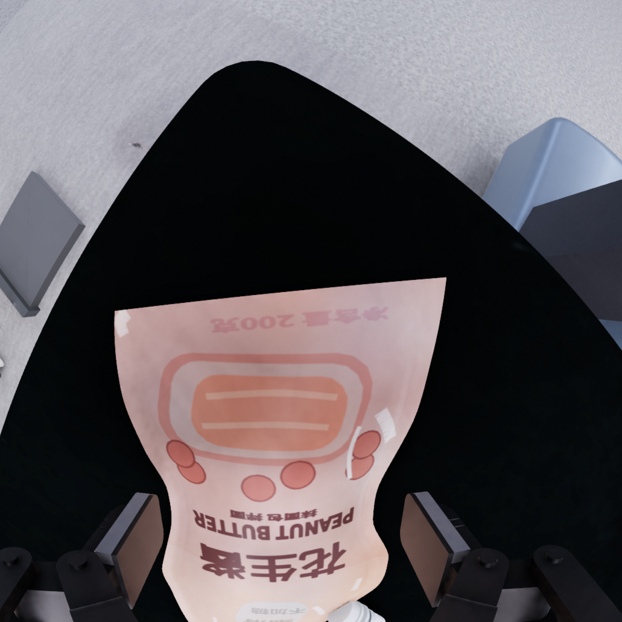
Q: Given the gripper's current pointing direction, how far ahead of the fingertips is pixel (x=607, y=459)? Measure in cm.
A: roughly 2.2 cm
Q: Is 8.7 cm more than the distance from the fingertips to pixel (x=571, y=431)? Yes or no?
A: no
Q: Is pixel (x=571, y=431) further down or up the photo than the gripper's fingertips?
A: up
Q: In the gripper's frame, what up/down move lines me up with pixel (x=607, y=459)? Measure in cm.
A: down: 1.5 cm
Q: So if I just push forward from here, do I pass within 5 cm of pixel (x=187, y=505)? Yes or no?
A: yes
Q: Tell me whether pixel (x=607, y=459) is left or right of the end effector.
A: right
